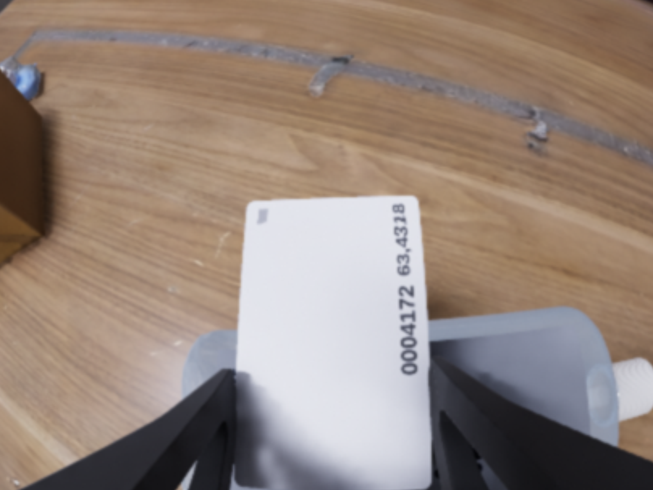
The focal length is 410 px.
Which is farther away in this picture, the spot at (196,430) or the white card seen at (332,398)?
Probably the white card seen at (332,398).
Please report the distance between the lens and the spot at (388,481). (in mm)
Maybe 98 mm.
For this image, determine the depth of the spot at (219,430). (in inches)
The depth is 3.8 in.
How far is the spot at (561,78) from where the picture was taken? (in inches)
Looks like 11.5 in.
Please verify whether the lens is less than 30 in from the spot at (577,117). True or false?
True
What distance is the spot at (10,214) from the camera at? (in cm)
24.1 cm.
